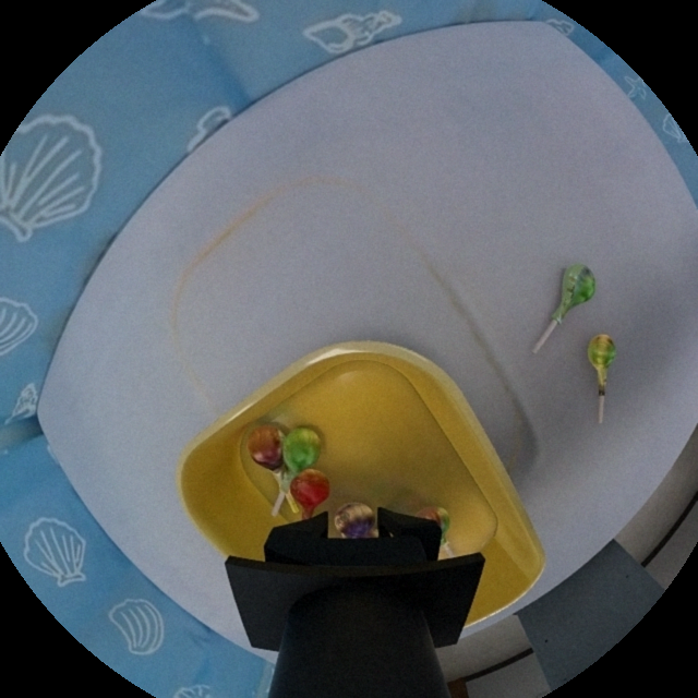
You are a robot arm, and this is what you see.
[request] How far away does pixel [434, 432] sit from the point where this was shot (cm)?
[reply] Pixel [434, 432] appears at a camera distance of 17.4 centimeters.
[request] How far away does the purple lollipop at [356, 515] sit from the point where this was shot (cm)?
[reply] The purple lollipop at [356, 515] appears at a camera distance of 16.2 centimeters.
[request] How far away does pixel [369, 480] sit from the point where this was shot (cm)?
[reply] Pixel [369, 480] appears at a camera distance of 18.0 centimeters.
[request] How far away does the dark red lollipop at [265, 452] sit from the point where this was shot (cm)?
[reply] The dark red lollipop at [265, 452] appears at a camera distance of 15.4 centimeters.
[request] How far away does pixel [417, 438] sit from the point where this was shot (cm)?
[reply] Pixel [417, 438] appears at a camera distance of 17.5 centimeters.
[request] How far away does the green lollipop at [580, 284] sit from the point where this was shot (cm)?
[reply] The green lollipop at [580, 284] appears at a camera distance of 14.0 centimeters.
